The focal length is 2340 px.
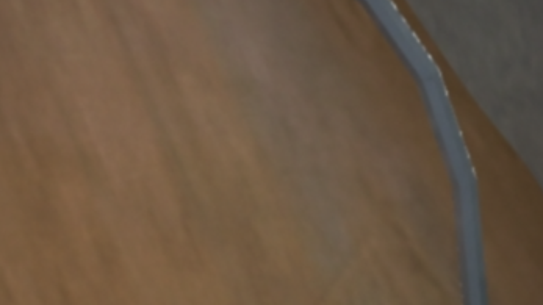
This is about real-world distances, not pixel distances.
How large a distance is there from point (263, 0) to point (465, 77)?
0.405 metres

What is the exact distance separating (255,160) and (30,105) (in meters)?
0.192

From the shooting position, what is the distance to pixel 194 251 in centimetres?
172.7

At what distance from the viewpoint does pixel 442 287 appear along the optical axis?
5.542 feet

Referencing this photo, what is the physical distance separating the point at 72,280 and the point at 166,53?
0.839 feet

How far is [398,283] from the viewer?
169.4 centimetres

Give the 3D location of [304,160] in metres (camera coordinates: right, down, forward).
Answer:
(0.025, 0.006, 1.792)

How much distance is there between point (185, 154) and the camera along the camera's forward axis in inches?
70.99

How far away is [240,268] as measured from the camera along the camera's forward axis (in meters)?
1.712

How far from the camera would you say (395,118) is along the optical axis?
5.978ft

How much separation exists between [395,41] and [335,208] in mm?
1408

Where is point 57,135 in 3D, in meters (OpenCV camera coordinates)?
(-0.166, -0.013, 1.825)

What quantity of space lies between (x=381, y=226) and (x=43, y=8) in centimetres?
37.8

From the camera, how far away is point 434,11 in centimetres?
158.8

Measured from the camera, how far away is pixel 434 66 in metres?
0.348

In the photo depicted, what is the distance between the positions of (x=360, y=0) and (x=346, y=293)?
4.428ft

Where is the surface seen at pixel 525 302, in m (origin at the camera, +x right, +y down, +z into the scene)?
(0.182, 0.108, 1.675)

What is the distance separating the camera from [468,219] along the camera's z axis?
35.2 cm
